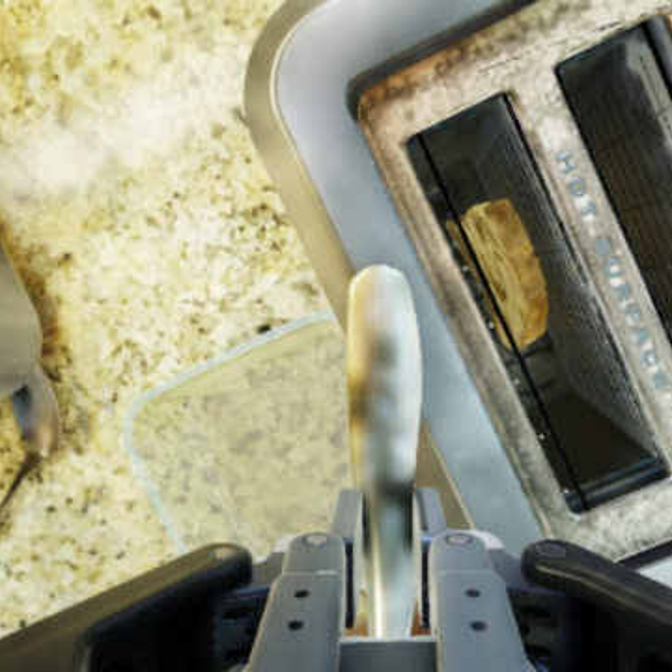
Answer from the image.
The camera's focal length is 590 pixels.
What is the remaining forward travel for the fingers to reach the steel spoon located at x=38, y=419 in millimetres? Write numbers in words.
=> Two hundred forty-five millimetres
Work out how far left or right the steel spoon located at x=38, y=419 is from the claw. Use millimetres. Write numbers in words.
=> Left two hundred forty-six millimetres
